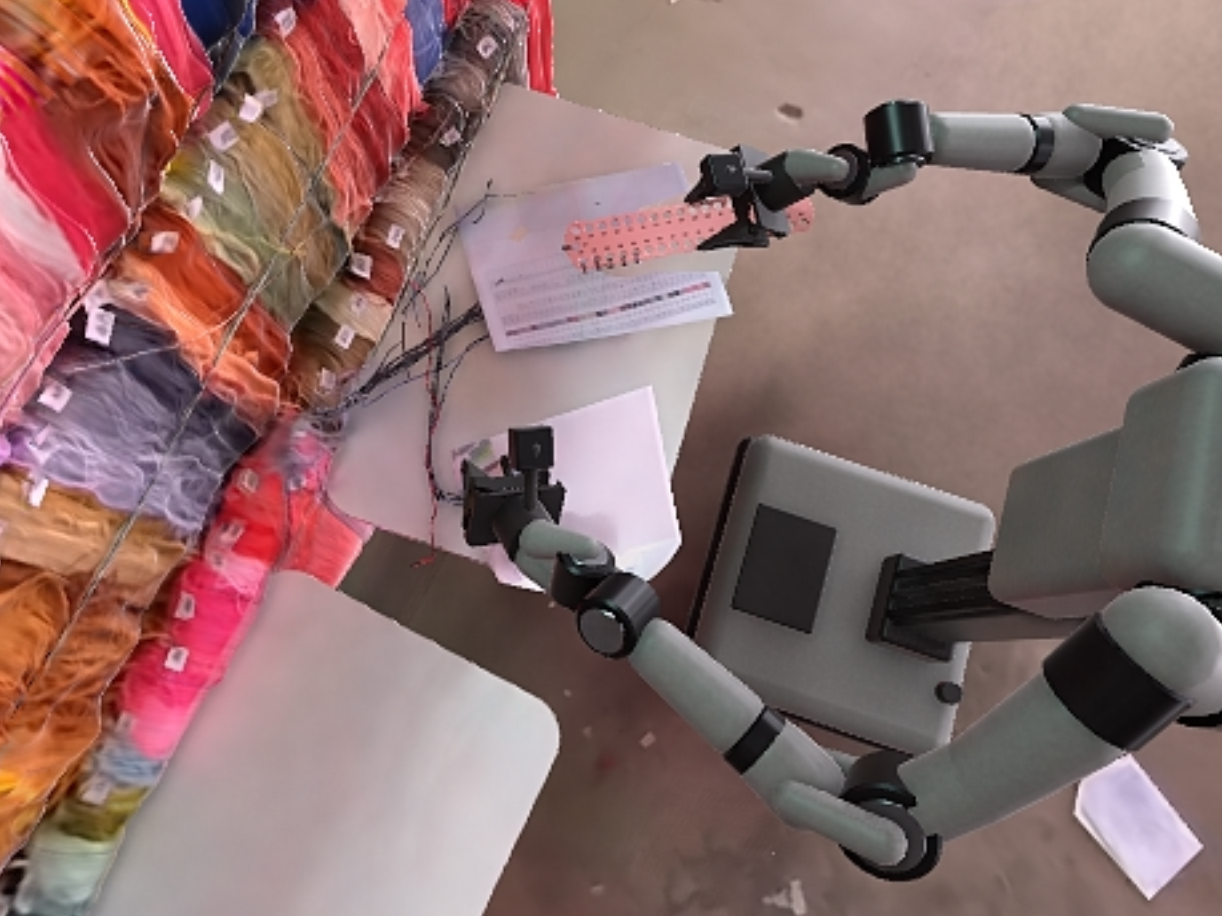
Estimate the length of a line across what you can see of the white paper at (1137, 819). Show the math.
True size ≈ 15.2 cm
Edges: (1104, 849), (1163, 797)
Size in pixels = sqrt((1163 - 1104)^2 + (849 - 797)^2) = 79 px
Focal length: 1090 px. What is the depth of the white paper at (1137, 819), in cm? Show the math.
Depth = focal length * true size / size in pixels = 1090 * 15.2 / 79 = 209.7 cm
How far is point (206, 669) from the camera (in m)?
1.174
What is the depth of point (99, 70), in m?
0.650
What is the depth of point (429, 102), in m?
1.281
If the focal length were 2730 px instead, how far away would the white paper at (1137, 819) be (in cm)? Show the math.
Depth = focal length * true size / size in pixels = 2730 * 15.2 / 79 = 525.3 cm
